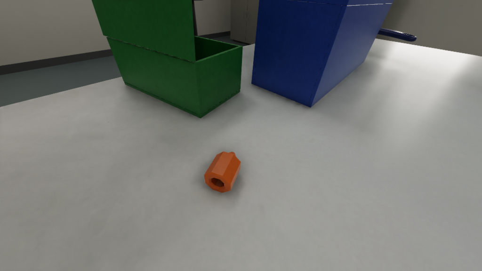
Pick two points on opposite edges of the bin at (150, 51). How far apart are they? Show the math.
Real size ≈ 18.6 cm
Edge pixels: (114, 59), (241, 59)
Size in the image = 241 − 114 = 127 px
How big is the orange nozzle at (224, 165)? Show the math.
Real size ≈ 3.6 cm
Edge pixels: (214, 190), (231, 151)
Size in the image = √((231 − 214)² + (190 − 151)²) = 43 px
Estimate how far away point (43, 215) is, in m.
0.13
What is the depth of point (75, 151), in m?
0.17
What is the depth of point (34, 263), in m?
0.10
